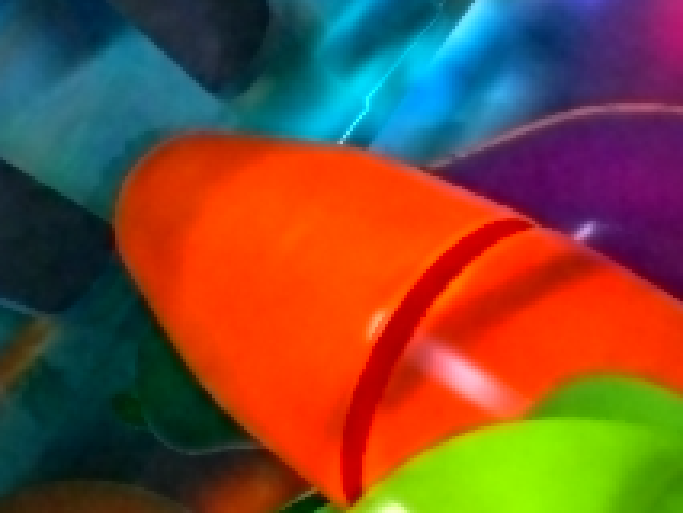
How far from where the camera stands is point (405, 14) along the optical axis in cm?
23.6

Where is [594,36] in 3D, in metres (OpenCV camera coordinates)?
(0.031, -0.027, 0.236)

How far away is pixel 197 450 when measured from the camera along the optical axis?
0.724 feet

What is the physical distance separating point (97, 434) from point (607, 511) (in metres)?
0.149

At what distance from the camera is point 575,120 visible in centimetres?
21.3

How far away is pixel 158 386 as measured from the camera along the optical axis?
21.7 cm

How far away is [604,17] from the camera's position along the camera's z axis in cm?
23.6

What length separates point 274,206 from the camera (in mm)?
183

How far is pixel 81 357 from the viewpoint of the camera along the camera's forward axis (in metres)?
0.226

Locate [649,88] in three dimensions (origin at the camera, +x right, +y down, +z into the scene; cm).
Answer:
(3.7, -2.0, 23.5)

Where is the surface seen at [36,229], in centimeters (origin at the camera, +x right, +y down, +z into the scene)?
(-3.8, -0.3, 24.1)

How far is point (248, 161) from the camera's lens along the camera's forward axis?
18.9cm

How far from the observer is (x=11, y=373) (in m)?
0.213
